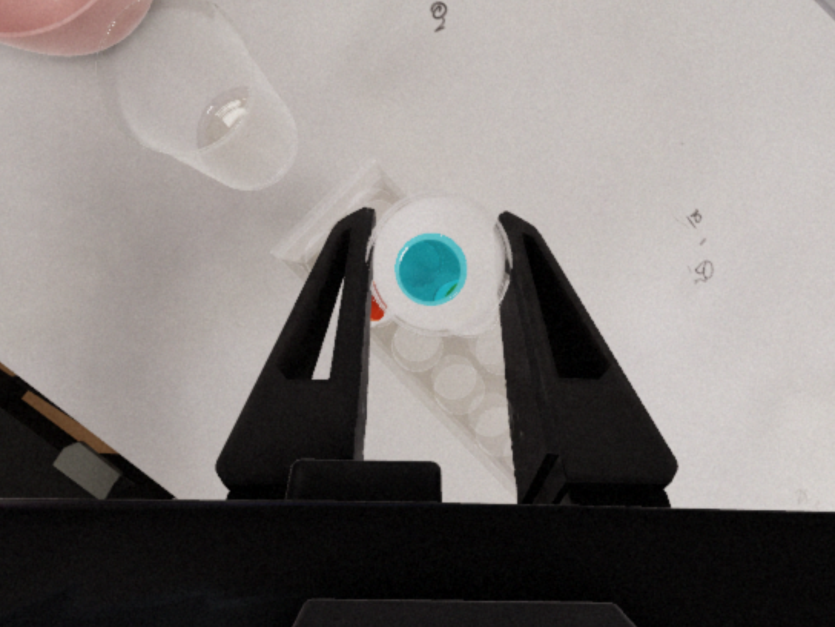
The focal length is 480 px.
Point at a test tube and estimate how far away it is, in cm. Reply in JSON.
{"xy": [448, 289], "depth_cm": 17.2}
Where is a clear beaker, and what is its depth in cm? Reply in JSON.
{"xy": [197, 65], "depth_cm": 29.6}
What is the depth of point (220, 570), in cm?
4.7
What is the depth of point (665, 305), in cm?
35.9
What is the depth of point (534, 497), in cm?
8.0
